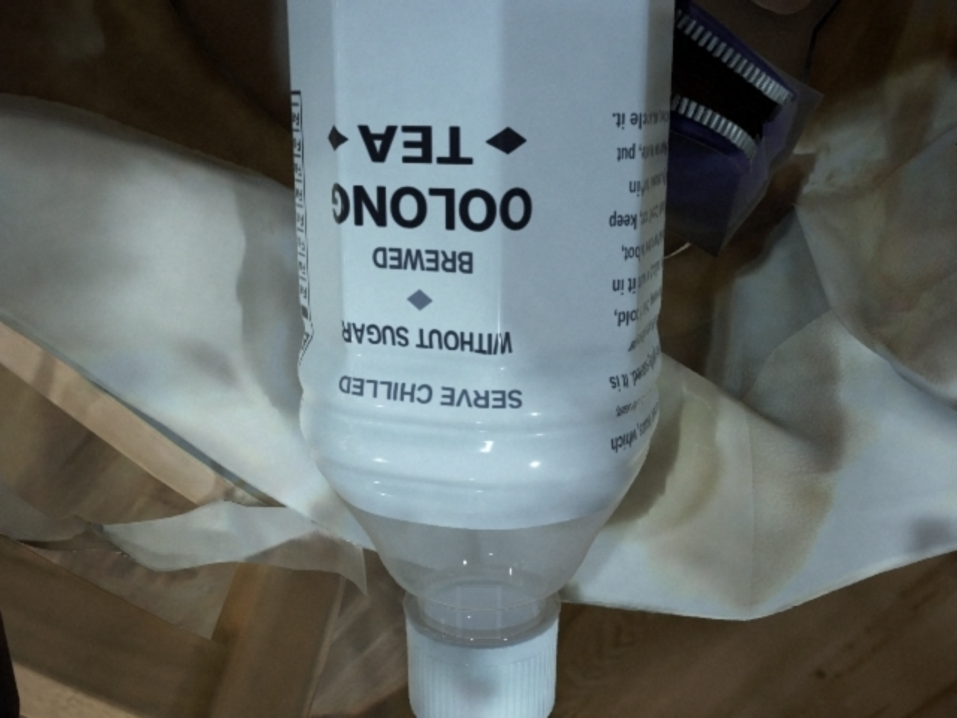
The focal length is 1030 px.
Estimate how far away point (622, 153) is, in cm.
16.2
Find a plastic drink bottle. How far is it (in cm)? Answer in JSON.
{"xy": [530, 302], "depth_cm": 16.1}
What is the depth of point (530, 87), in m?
0.153
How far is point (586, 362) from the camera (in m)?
0.169
